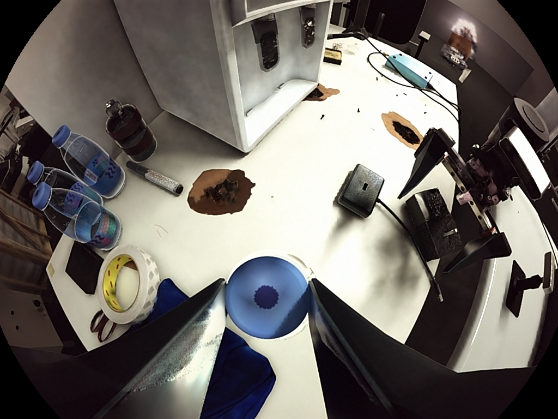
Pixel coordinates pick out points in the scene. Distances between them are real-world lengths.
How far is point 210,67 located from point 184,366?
243 millimetres

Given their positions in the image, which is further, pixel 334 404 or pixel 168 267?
pixel 168 267

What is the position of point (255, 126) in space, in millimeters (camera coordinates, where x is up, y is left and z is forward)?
(135, 38, 321)

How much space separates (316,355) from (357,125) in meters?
0.387

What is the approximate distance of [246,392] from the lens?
186mm

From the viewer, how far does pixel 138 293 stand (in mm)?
202

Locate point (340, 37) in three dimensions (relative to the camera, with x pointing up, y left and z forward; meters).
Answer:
(0.427, -0.152, 0.377)

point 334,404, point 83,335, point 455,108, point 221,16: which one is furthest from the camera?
point 455,108

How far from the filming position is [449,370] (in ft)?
0.068

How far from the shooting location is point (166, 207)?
0.945 feet

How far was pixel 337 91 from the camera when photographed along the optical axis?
0.393m

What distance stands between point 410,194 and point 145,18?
0.470 metres

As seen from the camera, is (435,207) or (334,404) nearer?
(334,404)

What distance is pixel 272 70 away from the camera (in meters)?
0.307

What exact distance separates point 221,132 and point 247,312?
0.281m

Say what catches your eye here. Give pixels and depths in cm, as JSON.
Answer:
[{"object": "black rectangular block", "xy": [424, 216], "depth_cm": 25.7}, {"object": "white patterned tape roll", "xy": [118, 261], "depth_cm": 23.6}, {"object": "black square box", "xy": [364, 189], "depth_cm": 29.1}, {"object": "water bottle", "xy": [63, 211], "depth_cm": 15.3}]

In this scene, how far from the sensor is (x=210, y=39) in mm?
144

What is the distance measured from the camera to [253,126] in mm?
321
